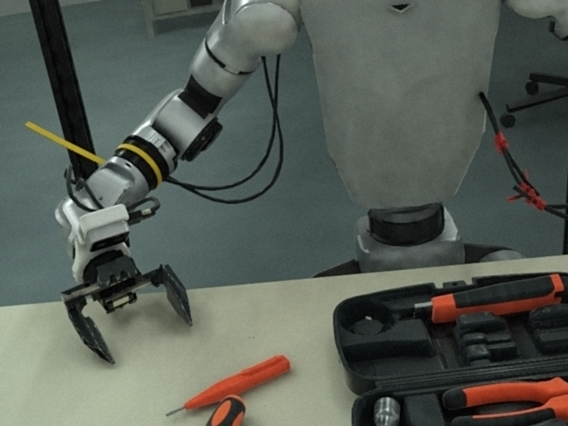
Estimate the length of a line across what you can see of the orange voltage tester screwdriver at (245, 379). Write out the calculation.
Physical size ≈ 12.4 cm
Endpoints: (166, 416), (288, 359)
Apparent size = √((288 - 166)² + (416 - 359)²) = 135 px
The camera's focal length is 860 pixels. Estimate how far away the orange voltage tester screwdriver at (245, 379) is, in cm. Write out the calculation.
Distance from the camera = focal length · physical size / apparent size = 860 · 12.4 / 135 = 79.0 cm
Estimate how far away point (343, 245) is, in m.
2.599
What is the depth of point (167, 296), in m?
0.904
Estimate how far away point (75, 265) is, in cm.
89.1
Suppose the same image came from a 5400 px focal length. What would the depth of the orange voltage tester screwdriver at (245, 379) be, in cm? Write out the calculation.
Distance from the camera = focal length · physical size / apparent size = 5400 · 12.4 / 135 = 496.0 cm
